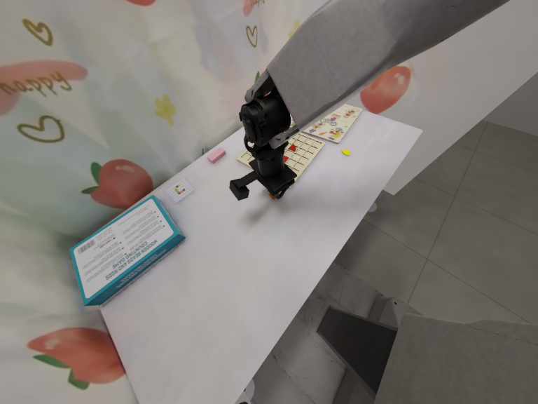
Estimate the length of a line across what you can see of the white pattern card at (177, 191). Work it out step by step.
Actual size ≈ 6.3 cm
Opposite edges: (171, 196), (188, 183)
Size in pixels = √((188 − 171)² + (196 − 183)²) = 21 px
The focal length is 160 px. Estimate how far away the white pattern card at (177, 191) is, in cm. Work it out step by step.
Depth = focal length × actual size / size in pixels = 160 × 6.3 / 21 = 48.0 cm
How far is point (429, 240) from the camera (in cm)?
107.0
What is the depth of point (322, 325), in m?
0.674
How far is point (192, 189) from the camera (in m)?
0.495
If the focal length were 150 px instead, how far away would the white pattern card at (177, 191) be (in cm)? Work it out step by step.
Depth = focal length × actual size / size in pixels = 150 × 6.3 / 21 = 45.0 cm
